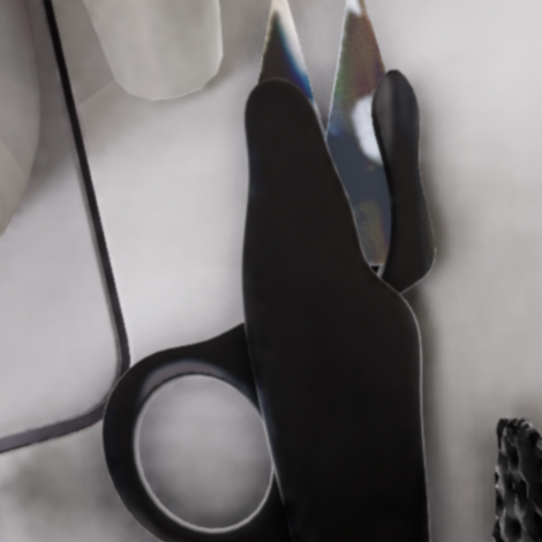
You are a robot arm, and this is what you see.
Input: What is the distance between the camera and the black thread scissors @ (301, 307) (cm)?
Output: ~10.2 cm
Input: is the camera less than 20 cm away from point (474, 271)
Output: Yes
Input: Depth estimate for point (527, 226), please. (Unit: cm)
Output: ~11.8 cm
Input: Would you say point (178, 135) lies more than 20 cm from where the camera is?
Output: No
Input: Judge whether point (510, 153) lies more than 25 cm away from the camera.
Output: No
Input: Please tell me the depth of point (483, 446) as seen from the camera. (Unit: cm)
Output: ~11.0 cm
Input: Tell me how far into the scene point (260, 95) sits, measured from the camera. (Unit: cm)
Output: ~10.8 cm
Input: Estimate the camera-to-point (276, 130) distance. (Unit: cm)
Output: ~10.7 cm
